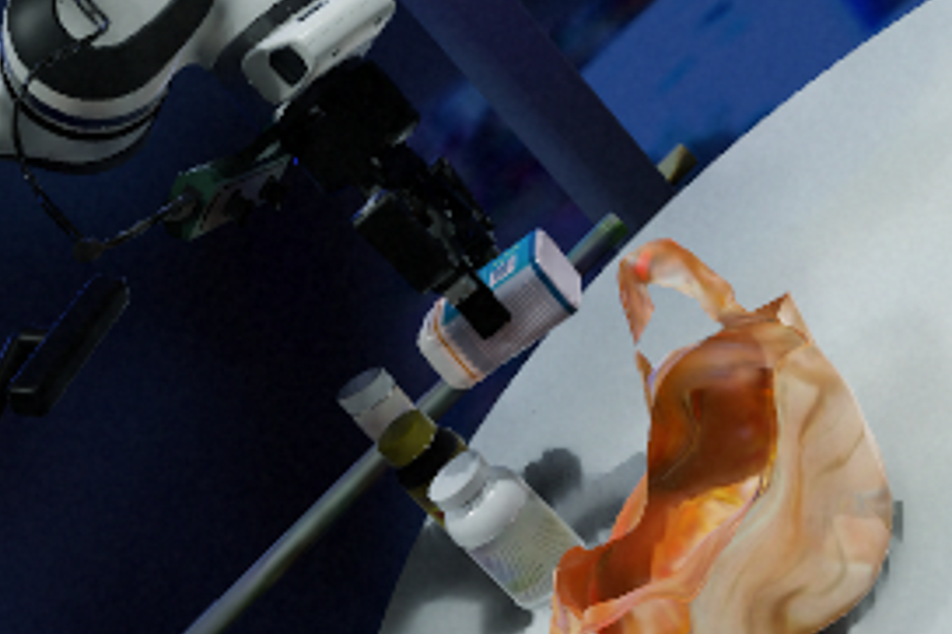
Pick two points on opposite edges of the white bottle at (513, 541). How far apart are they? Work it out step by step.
True size: about 5.5 cm
Edge pixels: (485, 570), (549, 506)
Size in pixels = sqrt((549 - 485)^2 + (570 - 506)^2) = 91 px
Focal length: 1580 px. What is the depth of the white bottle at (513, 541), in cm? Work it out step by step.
Depth = focal length * true size / size in pixels = 1580 * 5.5 / 91 = 95.5 cm
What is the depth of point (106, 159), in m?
0.969
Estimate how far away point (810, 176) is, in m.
1.175
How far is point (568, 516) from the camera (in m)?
1.038
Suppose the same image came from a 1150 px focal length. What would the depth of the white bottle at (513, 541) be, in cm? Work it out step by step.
Depth = focal length * true size / size in pixels = 1150 * 5.5 / 91 = 69.5 cm
